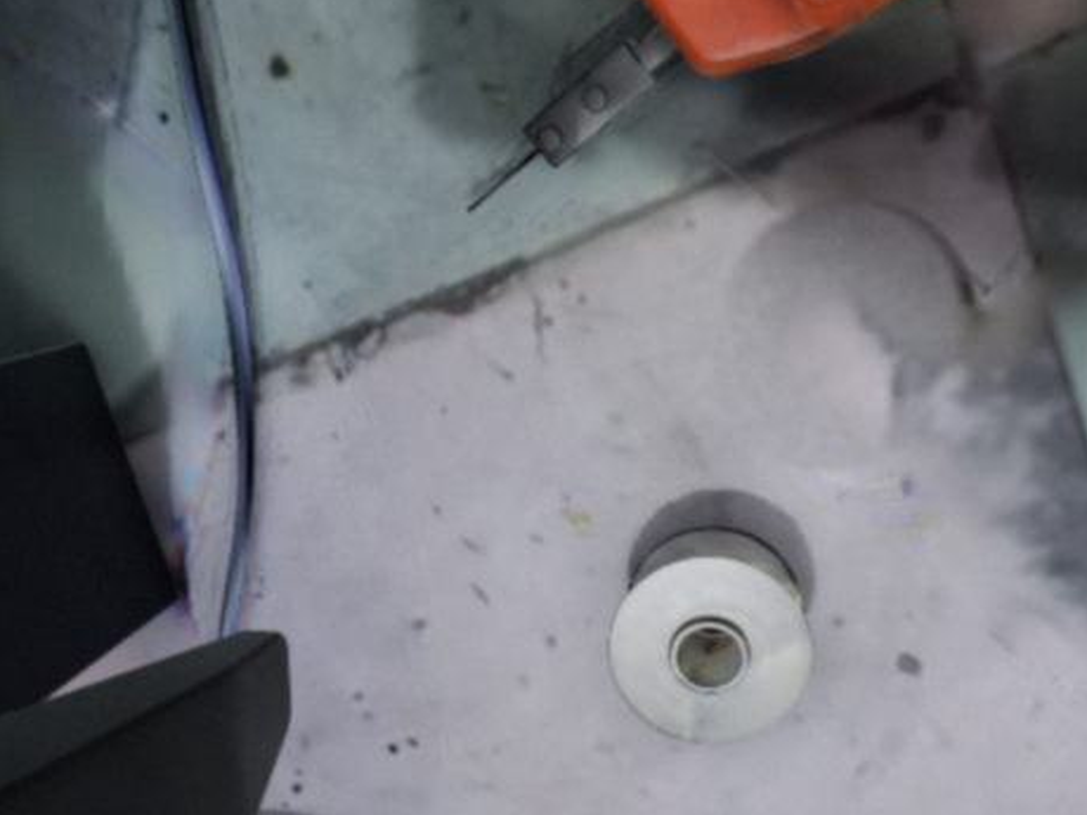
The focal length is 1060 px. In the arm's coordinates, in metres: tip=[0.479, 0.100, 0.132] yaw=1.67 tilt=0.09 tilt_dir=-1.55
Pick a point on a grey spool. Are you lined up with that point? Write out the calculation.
Grey spool: pixel (677, 655)
Spot straight below the gripper: (731, 391)
Error right in the picture ≈ -0.009 m
Error up in the picture ≈ -0.059 m
Picture right, in the arm's axes = (cos(yaw), sin(yaw)) = (cos(1.67), sin(1.67)) = (-0.099, 0.995)
Picture up, in the arm's axes = (-sin(yaw), cos(yaw)) = (-0.995, -0.099)
Move = error right * picture right + error up * picture up = -0.009 * (-0.099, 0.995) + (-0.059) * (-0.995, -0.099) = (0.060, -0.003) m
New position = tip + move = (0.479, 0.100) + (0.060, -0.003) = (0.539, 0.097) m
Length of the move = sqrt(0.060^2 + (-0.003)^2) = 0.060 m
Lined up (within 0.02 m)? 0.060 >= 0.02, so no
